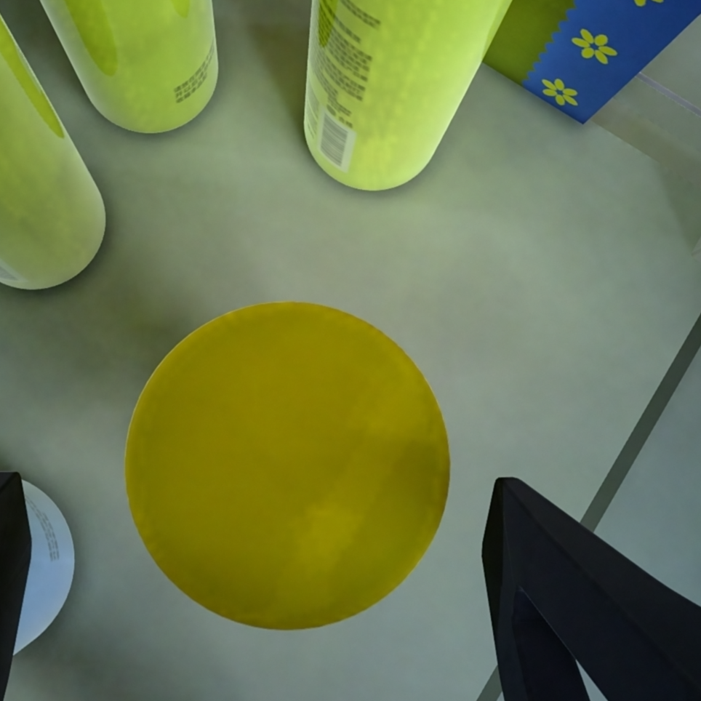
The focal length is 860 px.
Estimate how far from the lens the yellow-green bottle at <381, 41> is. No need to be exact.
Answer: around 0.20 m
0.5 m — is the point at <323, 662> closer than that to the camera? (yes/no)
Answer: yes
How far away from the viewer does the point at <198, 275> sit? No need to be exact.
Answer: around 0.30 m
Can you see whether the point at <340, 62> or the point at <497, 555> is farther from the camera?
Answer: the point at <340, 62>
